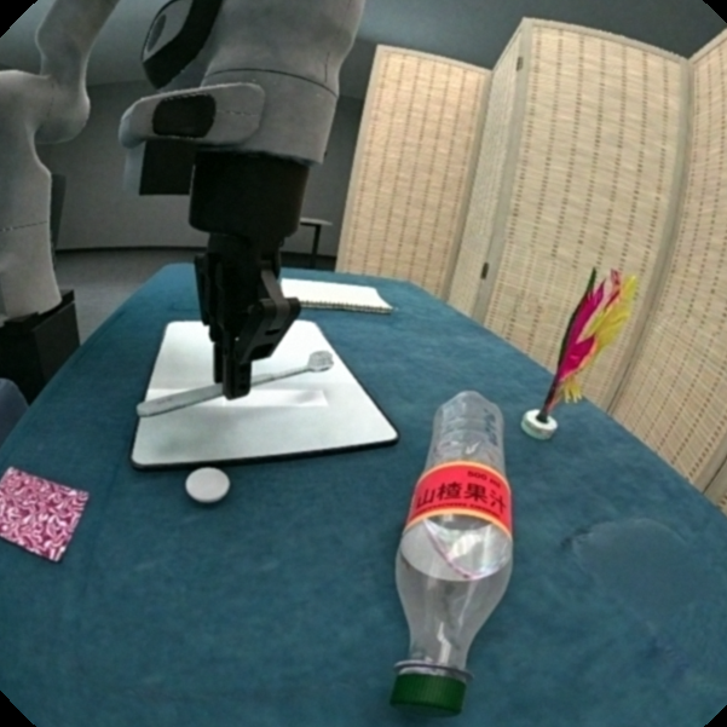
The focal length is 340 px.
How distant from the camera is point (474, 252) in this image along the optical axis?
107.1 cm

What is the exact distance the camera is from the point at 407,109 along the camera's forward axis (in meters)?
1.124

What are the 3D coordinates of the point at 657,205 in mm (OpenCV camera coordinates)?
(786, -428, 597)

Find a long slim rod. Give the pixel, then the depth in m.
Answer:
(186, 398), 0.228 m

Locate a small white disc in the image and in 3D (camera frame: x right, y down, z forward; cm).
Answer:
(206,488), at (-10.2, 8.0, 19.3)

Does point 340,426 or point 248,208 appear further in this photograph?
point 340,426

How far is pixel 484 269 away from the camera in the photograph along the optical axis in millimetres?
923

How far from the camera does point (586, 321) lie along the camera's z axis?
0.920 ft

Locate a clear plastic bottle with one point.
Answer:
(463, 563)

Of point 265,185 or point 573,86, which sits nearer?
point 265,185

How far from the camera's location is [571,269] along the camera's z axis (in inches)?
31.13

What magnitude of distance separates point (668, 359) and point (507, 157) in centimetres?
69.0

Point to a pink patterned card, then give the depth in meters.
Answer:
(16,515), 0.123 meters

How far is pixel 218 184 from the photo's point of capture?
0.514 ft

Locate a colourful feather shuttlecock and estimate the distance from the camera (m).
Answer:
[606, 332], 0.266 m

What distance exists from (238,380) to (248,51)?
0.215 meters

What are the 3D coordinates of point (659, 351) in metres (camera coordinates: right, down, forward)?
(0.738, -0.031, 0.620)

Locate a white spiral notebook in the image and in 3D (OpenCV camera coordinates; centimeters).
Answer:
[338, 298], at (-5.0, -12.8, 65.5)

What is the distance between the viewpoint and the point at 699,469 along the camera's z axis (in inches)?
14.97

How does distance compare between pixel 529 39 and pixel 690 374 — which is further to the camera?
pixel 529 39

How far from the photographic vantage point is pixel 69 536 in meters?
0.133

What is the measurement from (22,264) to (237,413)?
44.8 centimetres

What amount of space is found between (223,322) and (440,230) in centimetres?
132.4
